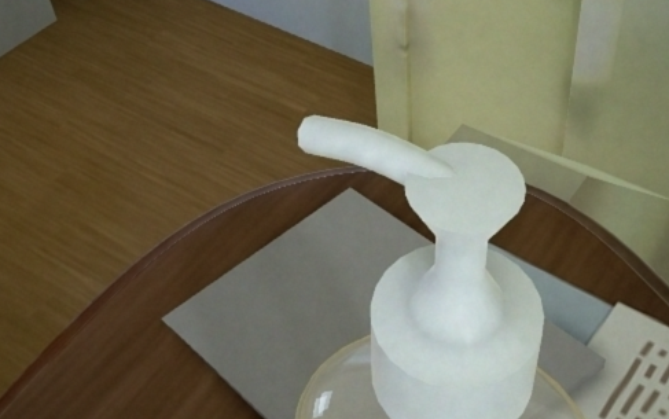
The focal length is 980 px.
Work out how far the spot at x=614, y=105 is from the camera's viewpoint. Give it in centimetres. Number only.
141.2
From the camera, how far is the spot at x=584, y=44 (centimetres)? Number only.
137.4
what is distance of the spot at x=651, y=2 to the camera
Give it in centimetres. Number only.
125.9
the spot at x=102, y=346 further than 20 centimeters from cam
Yes
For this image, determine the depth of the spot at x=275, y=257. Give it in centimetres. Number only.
50.7
